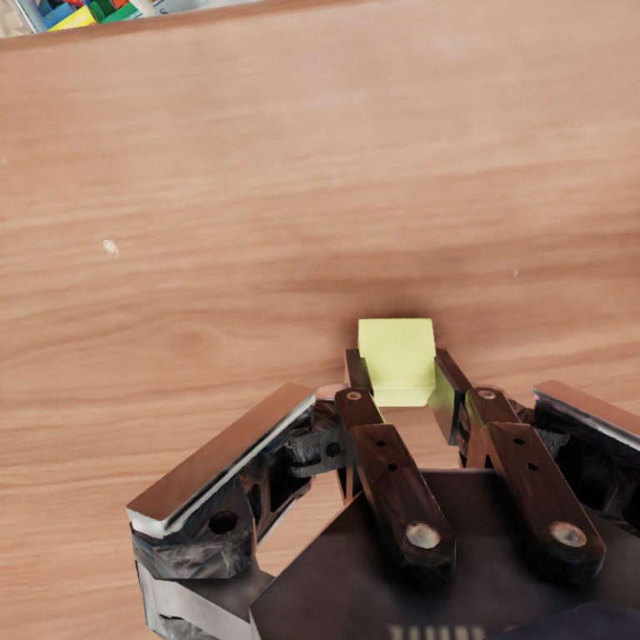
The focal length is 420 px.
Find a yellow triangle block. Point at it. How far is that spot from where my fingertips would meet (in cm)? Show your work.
Where the fingertips would meet: at (392, 369), depth ~ 17.3 cm
Yellow triangle block: at (413, 344), depth ~ 16.2 cm
Forward = object depth - fingertip depth = 16.2 - 17.3 = -1.1 cm
Right of the fingertips ~ 0.6 cm
Down from the fingertips ~ -1.1 cm
Distance = sqrt(forward**2 + right**2 + down**2) = sqrt((-1.1)**2 + 0.6**2 + (-1.1)**2) = 1.7 cm
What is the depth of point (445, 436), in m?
0.14
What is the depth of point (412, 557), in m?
0.07
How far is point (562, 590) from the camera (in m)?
0.07
